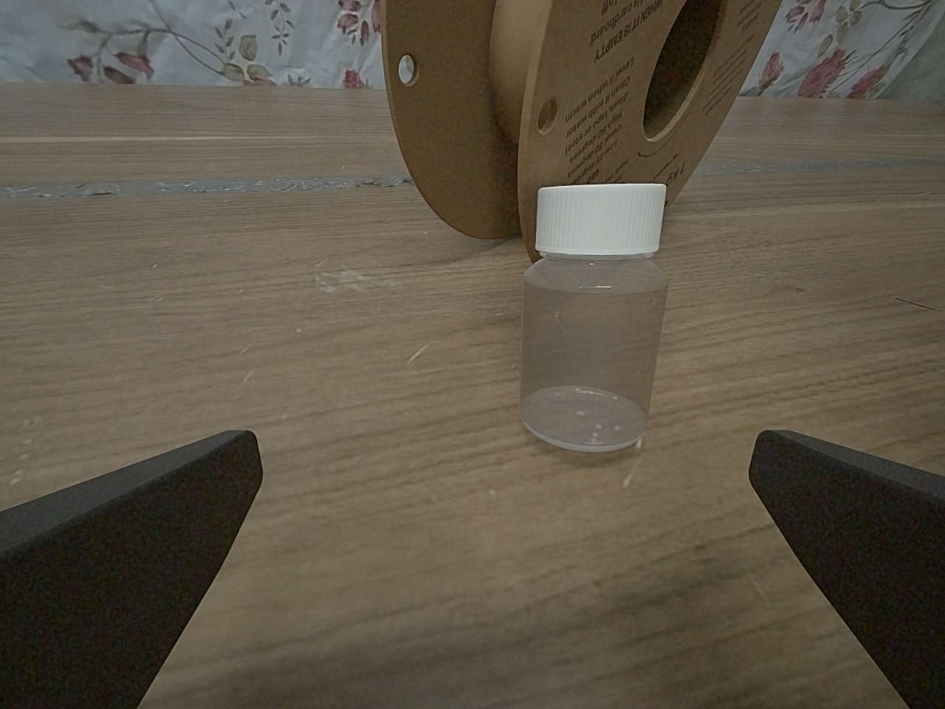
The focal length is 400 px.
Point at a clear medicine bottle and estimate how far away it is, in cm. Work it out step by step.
Pixel: (570, 331)
Edges: (520, 349), (657, 353)
Apparent size = √((657 - 520)² + (353 - 349)²) = 137 px
True size ≈ 4.2 cm
Depth = focal length × true size / apparent size = 400 × 4.2 / 137 = 12.3 cm
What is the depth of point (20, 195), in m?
0.25
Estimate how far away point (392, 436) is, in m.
0.15
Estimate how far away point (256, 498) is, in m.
0.13
